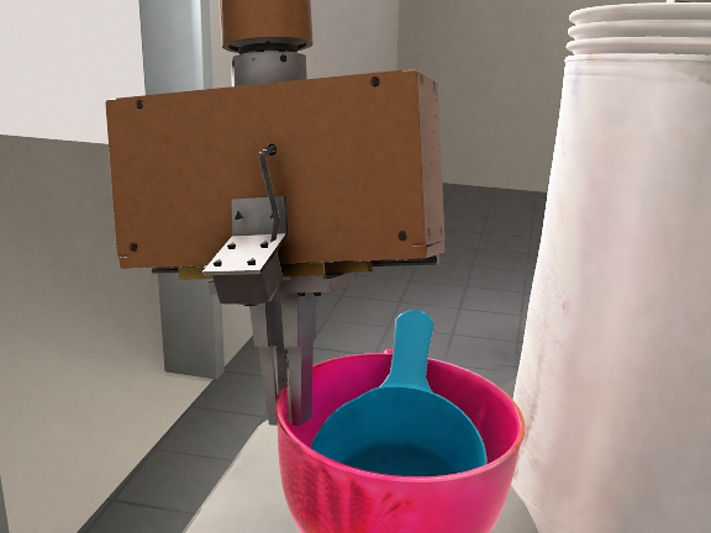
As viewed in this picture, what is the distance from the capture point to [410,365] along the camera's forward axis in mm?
448

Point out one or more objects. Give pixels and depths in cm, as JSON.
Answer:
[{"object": "white container", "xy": [575, 16], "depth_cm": 48.5}]

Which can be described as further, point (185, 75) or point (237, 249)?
point (185, 75)

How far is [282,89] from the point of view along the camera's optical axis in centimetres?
38.4

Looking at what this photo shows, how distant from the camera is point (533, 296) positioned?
554 mm

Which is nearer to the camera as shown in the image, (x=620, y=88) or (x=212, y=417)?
(x=620, y=88)

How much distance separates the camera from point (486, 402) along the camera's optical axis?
1.443 feet

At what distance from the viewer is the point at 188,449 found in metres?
1.928

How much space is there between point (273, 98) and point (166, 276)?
1834 mm

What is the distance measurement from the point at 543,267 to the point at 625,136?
114 mm

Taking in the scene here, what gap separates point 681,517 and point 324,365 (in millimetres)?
241

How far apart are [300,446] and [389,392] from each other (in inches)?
3.22

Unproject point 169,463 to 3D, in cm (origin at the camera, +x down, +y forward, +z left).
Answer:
(43.5, 187.8, 41.0)

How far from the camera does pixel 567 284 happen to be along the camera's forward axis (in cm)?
50.7

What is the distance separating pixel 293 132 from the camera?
1.261 ft

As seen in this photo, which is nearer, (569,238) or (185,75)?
(569,238)

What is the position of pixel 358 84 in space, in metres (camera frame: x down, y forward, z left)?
(-0.080, 0.373, -0.001)

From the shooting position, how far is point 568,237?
501 mm
